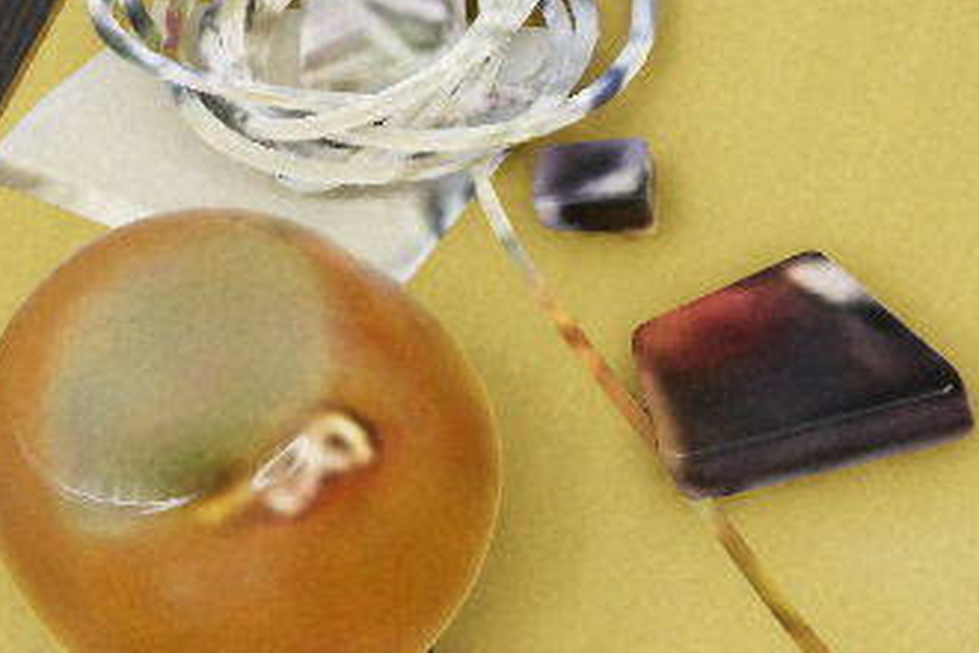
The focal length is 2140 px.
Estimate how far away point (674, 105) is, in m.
0.538
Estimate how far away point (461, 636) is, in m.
0.476
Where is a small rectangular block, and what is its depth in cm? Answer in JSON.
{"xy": [585, 179], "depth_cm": 51.4}
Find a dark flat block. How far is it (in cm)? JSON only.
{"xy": [796, 330], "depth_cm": 48.0}
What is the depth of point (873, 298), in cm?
47.9
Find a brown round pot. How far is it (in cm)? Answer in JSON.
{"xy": [315, 449], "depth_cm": 41.7}
